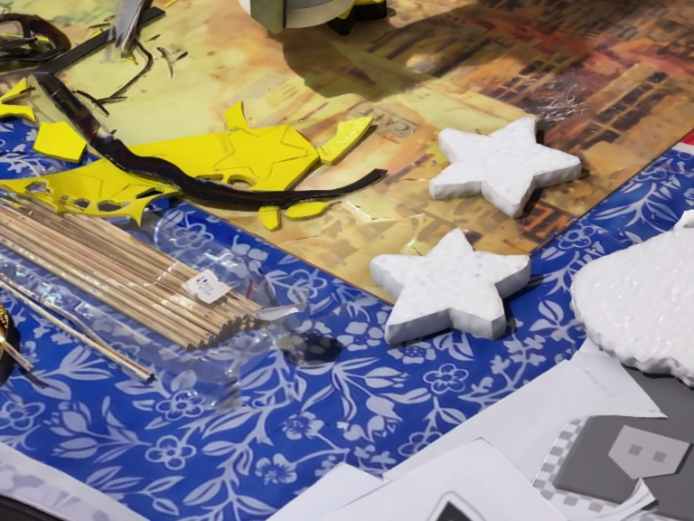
> Estimate the camera's range to the white foam star located at (450,292). (in m) Leave out the unit.
1.27
> Estimate how far the white foam star located at (450,292) lies from the small yellow foam scrap located at (349,135) in the physical scene. (in m) Leave out the unit.
0.16
> Which lies at the greater depth: the long black strip located at (64,99) or pixel (594,428)?
long black strip located at (64,99)
> Guess how far the small yellow foam scrap located at (349,135) is from the lens. (in m) Leave out the unit.
1.40
> What's the depth of pixel (202,469) in this frame in m? Leave out the unit.
1.20
> Is pixel (42,117) more remote from the camera than pixel (41,511)?
Yes
> Given pixel (192,439) and pixel (205,61), return the one farther from the camera.
pixel (205,61)
> Is pixel (129,376) in excess of 0.54 m from the lens?
Yes
